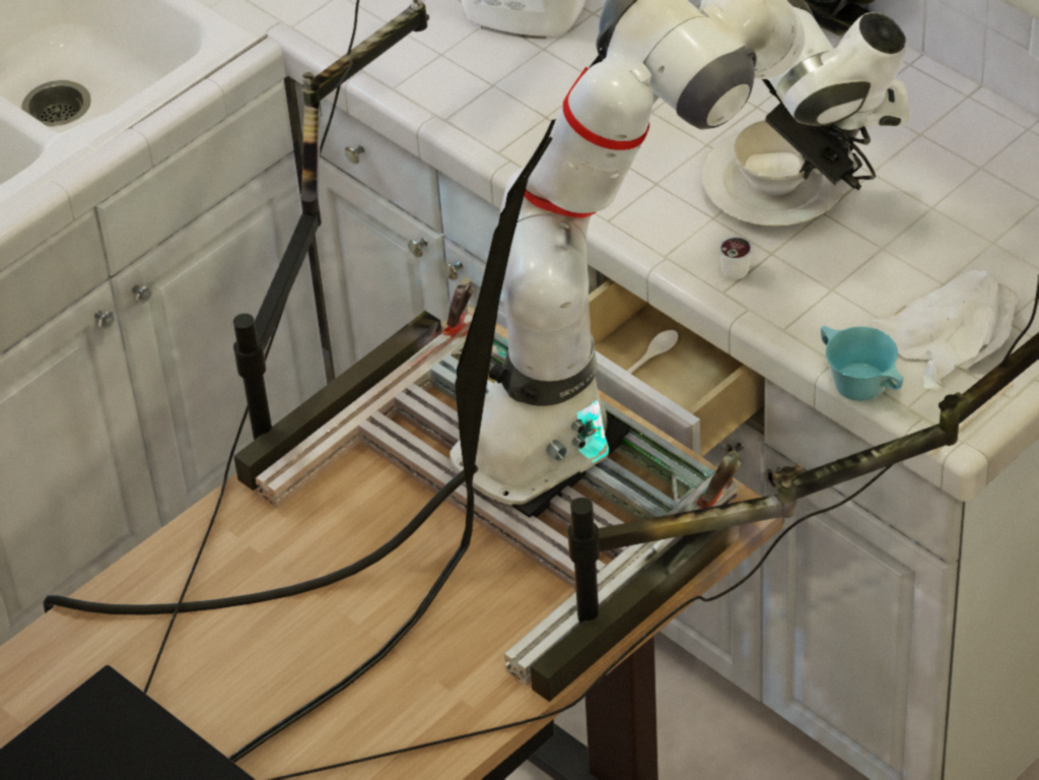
Input: What gripper opening do I need for the blue measuring cup near <862, 380> in feet?
Output: Approximately 0.3 feet.
Input: distance from camera to the bowl near <754, 141> in feet?
Output: Approximately 14.7 feet.
Input: What's the as-the-crow-flies distance from the bowl near <754, 141> to the blue measuring cup near <862, 380> in feet?
Output: Approximately 1.7 feet.
